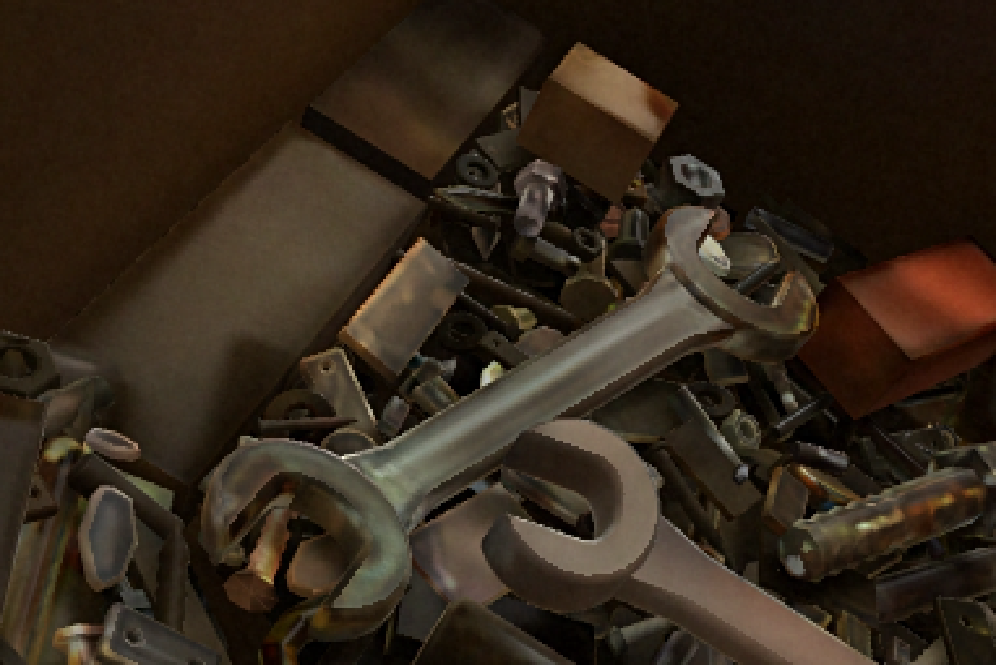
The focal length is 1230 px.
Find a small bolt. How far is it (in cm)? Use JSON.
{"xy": [541, 191], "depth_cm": 20.1}
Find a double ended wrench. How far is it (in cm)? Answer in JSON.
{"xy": [397, 486], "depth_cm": 15.3}
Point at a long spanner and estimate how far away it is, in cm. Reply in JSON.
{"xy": [658, 551], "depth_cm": 15.4}
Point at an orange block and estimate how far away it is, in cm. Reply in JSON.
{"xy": [932, 319], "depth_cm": 21.3}
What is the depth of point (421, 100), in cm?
21.7
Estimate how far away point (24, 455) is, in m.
0.12
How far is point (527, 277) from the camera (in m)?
0.21
